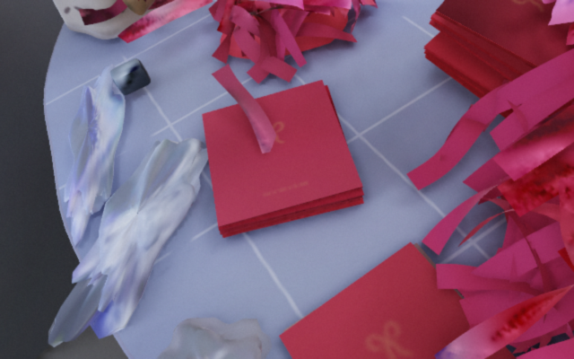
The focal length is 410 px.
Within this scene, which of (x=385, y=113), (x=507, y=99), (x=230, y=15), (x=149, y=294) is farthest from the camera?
(x=230, y=15)

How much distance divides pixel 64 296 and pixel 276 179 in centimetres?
105.5

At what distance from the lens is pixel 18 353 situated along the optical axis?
3.784 feet

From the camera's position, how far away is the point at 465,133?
36.0 centimetres

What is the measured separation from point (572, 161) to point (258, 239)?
0.845 ft

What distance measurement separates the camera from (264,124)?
0.423 meters

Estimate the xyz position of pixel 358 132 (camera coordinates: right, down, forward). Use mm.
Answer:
(77, -51, 438)

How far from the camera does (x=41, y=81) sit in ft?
2.642

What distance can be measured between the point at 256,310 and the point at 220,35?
382mm

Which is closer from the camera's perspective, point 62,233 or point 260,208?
point 260,208

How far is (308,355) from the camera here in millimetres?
324

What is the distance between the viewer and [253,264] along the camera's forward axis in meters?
0.381

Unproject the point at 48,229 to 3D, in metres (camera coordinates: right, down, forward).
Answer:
(-0.589, 0.123, 1.006)

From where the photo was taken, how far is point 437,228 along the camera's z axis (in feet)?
1.148

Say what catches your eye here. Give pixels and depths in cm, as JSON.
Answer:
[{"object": "flat red packaging", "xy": [305, 139], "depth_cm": 41.2}]

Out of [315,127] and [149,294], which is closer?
[149,294]

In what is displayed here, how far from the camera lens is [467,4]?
336 mm

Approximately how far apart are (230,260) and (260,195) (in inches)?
2.70
